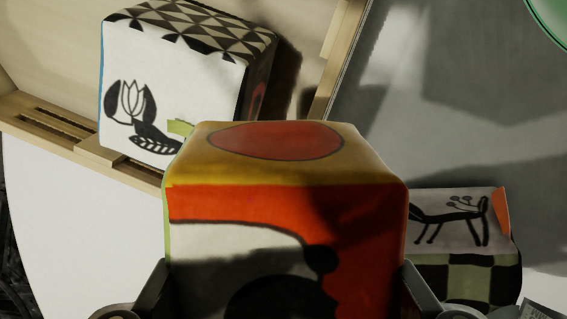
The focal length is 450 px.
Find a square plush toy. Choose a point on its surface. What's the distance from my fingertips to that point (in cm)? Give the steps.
Where the fingertips would meet: pixel (284, 269), depth ≈ 16.6 cm
Square plush toy: pixel (311, 265), depth ≈ 14.1 cm
Ahead = object depth − fingertip depth = 14.1 − 16.6 = -2.5 cm
Right of the fingertips ≈ 0.8 cm
Down from the fingertips ≈ -0.5 cm
Straight-line distance = √(ahead² + right² + down²) = √((-2.5)² + 0.8² + (-0.5)²) = 2.7 cm
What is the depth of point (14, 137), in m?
0.400
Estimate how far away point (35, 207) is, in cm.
43.5
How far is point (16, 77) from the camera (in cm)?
36.3
